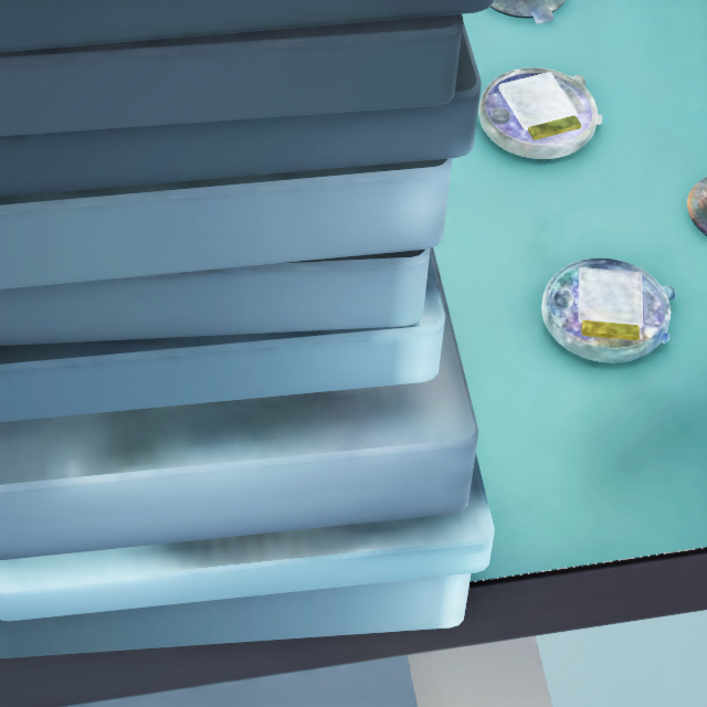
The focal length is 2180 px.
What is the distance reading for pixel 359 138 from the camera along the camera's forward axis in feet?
1.612

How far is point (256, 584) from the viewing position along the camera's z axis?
64.8 cm

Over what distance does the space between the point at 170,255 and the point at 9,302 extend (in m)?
0.041

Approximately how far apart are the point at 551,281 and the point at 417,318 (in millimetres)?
243

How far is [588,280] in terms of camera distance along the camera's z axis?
30.48 inches

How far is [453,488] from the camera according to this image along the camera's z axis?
643 mm

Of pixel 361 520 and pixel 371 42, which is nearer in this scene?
pixel 371 42

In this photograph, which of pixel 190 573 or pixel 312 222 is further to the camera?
pixel 190 573

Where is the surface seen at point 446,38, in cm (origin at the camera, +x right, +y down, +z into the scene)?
(2.0, -6.8, 46.7)

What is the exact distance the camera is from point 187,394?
0.545 metres

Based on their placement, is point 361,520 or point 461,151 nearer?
point 461,151

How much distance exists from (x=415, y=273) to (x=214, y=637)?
0.194 meters

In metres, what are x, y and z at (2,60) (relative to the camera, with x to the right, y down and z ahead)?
(-0.073, -0.061, 0.454)

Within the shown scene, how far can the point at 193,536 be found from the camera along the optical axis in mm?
641

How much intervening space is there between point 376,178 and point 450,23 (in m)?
0.047

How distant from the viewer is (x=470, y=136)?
0.498 m

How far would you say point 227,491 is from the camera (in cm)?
62.6

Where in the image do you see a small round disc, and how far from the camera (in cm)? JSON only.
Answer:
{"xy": [592, 317], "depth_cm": 76.3}
